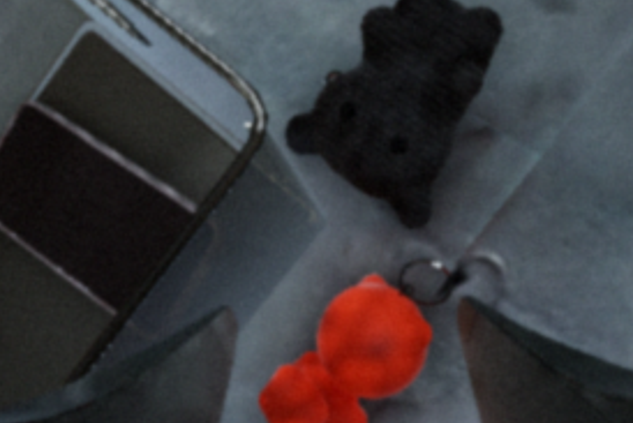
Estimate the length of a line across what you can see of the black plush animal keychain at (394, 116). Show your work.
Real span ≈ 7.5 cm
Edge pixels: (350, 184), (466, 8)
Span in the image = sqrt((466 - 350)^2 + (184 - 8)^2) = 211 px
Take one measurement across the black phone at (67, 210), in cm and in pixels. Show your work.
Real span ≈ 6.9 cm
Edge pixels: (34, 255), (113, 150)
Span in the image = sqrt((113 - 34)^2 + (255 - 150)^2) = 131 px
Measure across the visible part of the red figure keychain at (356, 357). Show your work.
Real span ≈ 4.1 cm
Edge pixels: (318, 329), (399, 390)
Span in the image = sqrt((399 - 318)^2 + (390 - 329)^2) = 101 px
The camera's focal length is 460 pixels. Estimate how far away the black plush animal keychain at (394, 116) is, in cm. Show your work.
Distance = focal length * real span / span in the image = 460 * 7.5 / 211 = 16.4 cm
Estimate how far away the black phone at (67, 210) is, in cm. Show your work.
Distance = focal length * real span / span in the image = 460 * 6.9 / 131 = 24.2 cm
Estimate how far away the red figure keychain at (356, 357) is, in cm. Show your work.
Distance = focal length * real span / span in the image = 460 * 4.1 / 101 = 18.7 cm
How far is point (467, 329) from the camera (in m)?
0.136
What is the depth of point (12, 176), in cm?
24.2
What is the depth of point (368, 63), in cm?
17.3
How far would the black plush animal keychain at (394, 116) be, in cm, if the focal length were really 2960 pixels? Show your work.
Distance = focal length * real span / span in the image = 2960 * 7.5 / 211 = 105.2 cm
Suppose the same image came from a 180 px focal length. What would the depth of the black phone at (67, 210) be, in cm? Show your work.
Distance = focal length * real span / span in the image = 180 * 6.9 / 131 = 9.5 cm
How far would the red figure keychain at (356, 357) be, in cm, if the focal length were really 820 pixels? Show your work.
Distance = focal length * real span / span in the image = 820 * 4.1 / 101 = 33.3 cm
